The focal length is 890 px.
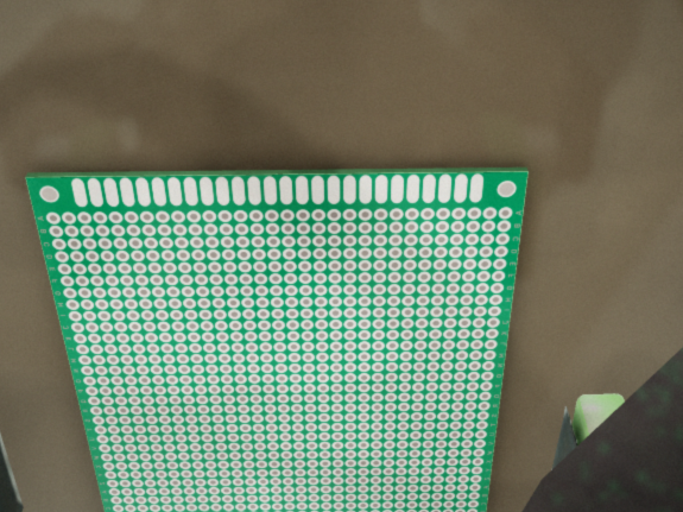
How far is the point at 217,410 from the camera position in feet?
0.560

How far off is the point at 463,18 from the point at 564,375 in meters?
0.074

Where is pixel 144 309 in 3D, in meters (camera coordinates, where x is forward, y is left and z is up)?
(0.157, 0.035, -0.009)

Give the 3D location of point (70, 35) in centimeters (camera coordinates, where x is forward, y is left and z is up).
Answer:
(13.0, 4.0, 3.2)

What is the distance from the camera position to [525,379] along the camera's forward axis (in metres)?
0.170

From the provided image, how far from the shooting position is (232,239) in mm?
148

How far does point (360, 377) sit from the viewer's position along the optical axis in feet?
0.545

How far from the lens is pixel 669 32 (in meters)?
0.131

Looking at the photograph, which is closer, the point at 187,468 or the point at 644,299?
the point at 644,299

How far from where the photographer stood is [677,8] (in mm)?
129

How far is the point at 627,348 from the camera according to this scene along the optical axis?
165 mm

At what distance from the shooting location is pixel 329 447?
177 millimetres

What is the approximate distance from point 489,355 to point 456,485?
35 mm

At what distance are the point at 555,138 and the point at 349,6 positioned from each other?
0.039 m

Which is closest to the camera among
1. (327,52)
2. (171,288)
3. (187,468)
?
(327,52)

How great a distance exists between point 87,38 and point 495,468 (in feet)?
0.378

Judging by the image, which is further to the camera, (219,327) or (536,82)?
(219,327)
